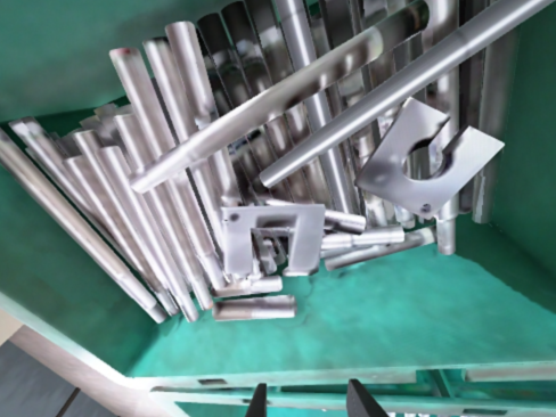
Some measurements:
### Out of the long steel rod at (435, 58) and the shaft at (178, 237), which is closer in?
long steel rod

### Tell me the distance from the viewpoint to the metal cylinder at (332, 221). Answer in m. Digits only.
0.136

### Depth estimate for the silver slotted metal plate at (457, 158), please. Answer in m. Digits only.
0.115

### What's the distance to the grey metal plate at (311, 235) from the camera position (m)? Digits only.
0.134

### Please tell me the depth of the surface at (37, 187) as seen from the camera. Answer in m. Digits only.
0.131

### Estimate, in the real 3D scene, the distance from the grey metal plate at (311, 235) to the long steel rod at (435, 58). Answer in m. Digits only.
0.091

